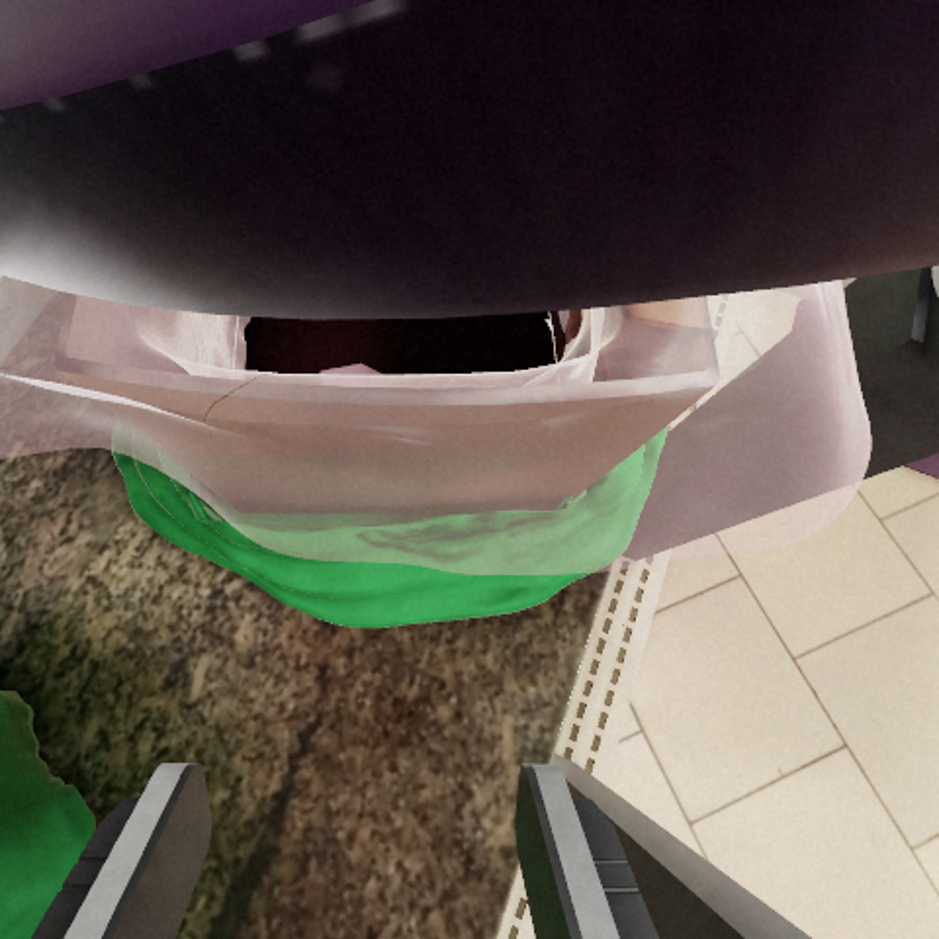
| lateral correction for pixel <85, 208> | 0.041 m left. |
| pixel <85, 208> depth from viewpoint | 0.078 m. |
| pixel <85, 208> vertical offset from gripper line, tool frame | 0.106 m up. |
